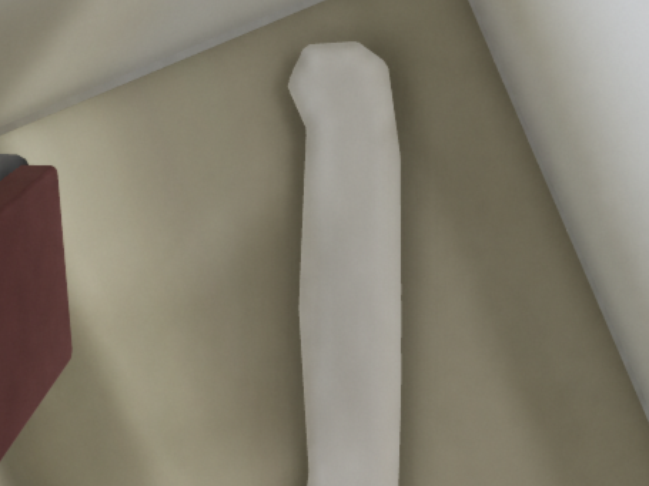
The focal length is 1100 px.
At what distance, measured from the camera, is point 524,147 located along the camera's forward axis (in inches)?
10.27

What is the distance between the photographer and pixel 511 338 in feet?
0.85

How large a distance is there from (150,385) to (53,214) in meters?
0.17

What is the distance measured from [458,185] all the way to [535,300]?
0.03 meters

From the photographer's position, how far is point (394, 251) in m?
0.25

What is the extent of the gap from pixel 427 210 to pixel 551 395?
0.05 meters

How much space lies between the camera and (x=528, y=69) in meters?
0.24

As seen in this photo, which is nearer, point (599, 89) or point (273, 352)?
point (599, 89)

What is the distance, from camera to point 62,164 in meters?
0.27

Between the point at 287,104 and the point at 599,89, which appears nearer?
the point at 599,89

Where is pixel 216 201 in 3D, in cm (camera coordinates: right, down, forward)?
(-2.6, -1.0, 26.5)

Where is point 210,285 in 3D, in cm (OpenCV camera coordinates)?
(-2.7, 1.0, 26.4)

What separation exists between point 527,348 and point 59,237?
0.570ft

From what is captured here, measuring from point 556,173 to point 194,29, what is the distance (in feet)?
0.30

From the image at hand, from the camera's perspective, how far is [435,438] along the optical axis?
0.850 feet

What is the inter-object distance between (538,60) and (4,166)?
158 mm

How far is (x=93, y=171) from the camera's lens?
267 millimetres

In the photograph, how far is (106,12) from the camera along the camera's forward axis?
232 millimetres

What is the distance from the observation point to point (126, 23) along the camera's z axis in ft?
0.79

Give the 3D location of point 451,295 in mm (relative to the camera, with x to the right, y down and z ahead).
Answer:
(30, 13, 260)
